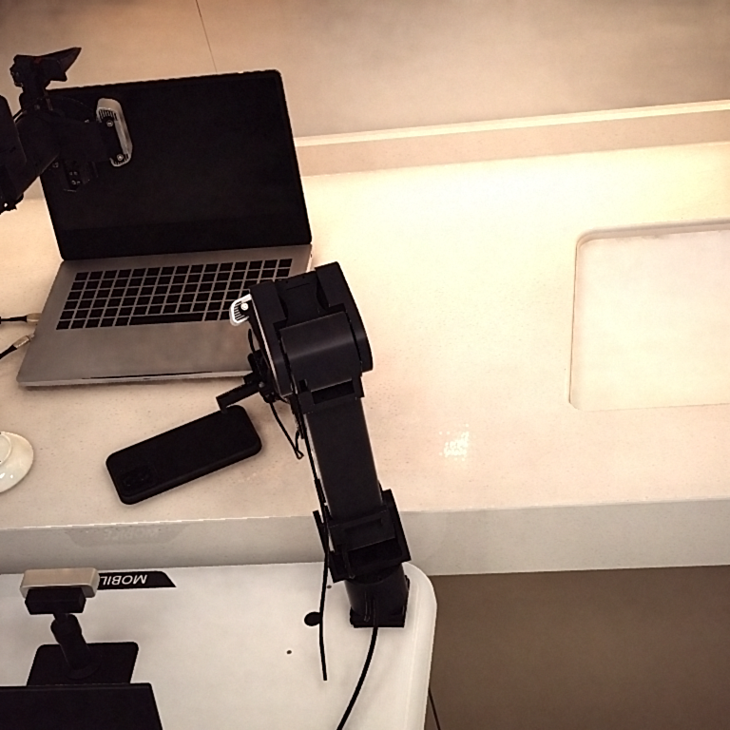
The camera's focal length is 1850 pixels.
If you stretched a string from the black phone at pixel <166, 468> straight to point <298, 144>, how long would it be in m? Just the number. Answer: 0.53
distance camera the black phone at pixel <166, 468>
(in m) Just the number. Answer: 1.99
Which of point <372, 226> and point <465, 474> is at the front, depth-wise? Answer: point <465, 474>
